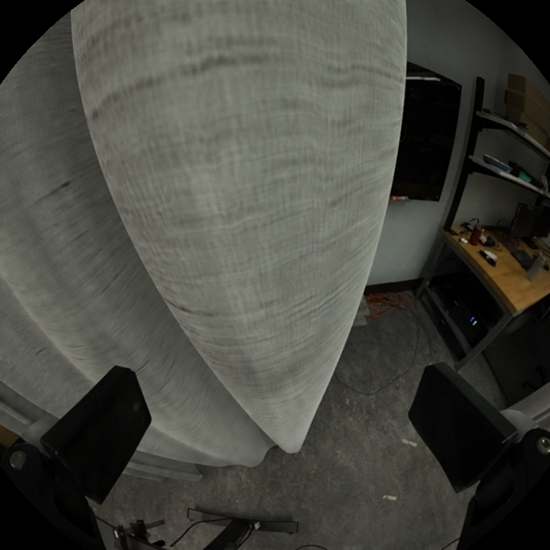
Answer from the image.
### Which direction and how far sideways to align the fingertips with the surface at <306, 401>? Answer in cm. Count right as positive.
2.1

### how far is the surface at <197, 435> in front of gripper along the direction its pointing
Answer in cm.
19.6

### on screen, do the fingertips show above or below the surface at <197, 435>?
above

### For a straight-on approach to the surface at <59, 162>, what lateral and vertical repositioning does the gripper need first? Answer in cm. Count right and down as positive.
-11.4, -9.0

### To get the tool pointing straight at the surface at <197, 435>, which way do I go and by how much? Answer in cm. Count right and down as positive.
-13.7, 28.6

